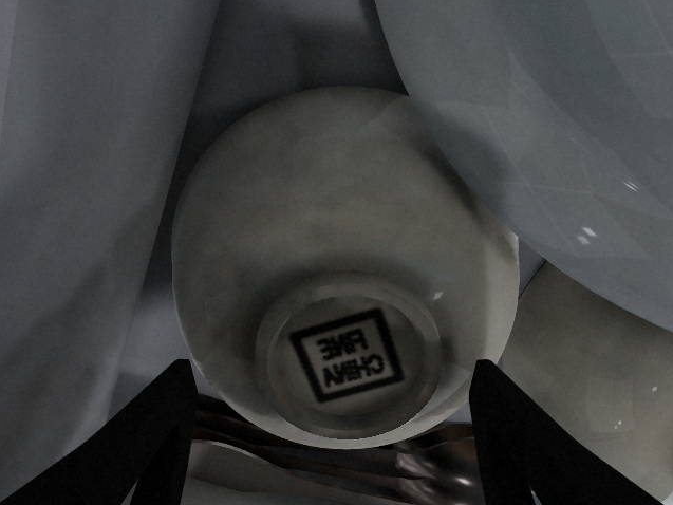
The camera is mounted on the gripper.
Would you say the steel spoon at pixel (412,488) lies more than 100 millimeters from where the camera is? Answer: yes
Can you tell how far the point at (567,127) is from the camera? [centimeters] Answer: 9.8 centimeters
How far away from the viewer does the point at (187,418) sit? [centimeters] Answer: 11.4 centimeters
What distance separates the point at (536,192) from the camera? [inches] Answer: 4.2 inches
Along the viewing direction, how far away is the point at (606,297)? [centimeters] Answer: 10.9 centimeters
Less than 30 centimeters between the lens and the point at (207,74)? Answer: yes
